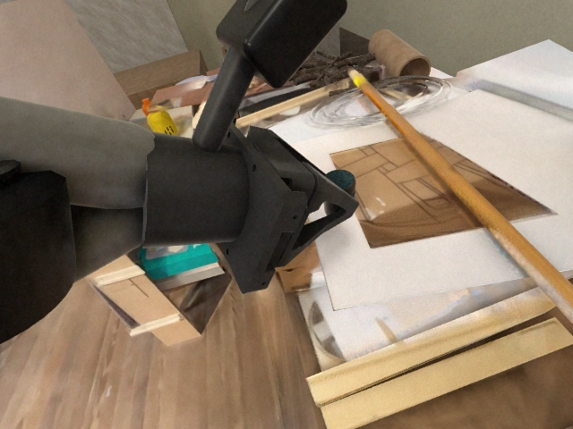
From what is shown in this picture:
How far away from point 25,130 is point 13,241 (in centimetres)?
3.0

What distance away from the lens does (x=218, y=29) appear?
0.352 ft

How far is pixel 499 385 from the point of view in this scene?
22.9 cm

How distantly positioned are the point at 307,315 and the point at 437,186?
8.10 inches

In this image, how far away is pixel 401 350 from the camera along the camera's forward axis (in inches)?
9.41

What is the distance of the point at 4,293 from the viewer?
67mm

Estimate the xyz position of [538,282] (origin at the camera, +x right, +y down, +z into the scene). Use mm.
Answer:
(182, 49, 176)

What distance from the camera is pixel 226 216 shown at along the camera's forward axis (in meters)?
0.12

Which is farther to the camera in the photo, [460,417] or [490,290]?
[490,290]

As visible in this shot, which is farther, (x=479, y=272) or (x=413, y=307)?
(x=413, y=307)

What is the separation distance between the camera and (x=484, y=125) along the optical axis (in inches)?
12.37

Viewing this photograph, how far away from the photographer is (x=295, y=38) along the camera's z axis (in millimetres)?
91

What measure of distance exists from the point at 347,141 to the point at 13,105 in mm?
331

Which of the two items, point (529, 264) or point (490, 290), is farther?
point (490, 290)

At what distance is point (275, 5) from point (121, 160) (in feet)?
0.25

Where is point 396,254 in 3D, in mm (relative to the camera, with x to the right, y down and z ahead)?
(99, 36, 221)

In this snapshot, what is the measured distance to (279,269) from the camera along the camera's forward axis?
0.28 metres
